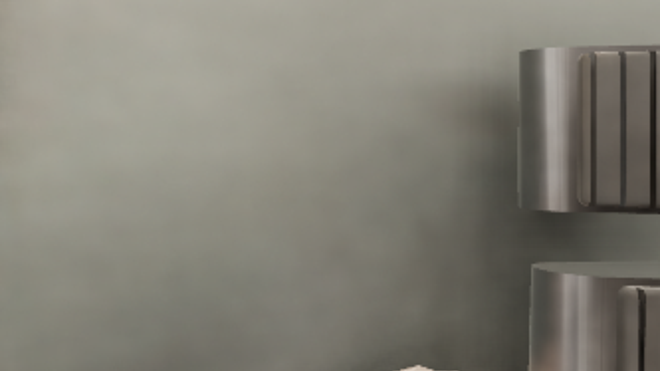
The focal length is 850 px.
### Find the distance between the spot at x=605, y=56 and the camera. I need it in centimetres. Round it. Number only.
12

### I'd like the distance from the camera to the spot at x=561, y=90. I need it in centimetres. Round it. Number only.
12

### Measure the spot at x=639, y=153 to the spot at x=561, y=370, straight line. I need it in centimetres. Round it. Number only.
3

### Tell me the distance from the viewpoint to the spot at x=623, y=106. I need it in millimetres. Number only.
120

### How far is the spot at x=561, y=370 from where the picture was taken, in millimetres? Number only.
108

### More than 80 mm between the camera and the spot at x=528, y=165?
yes

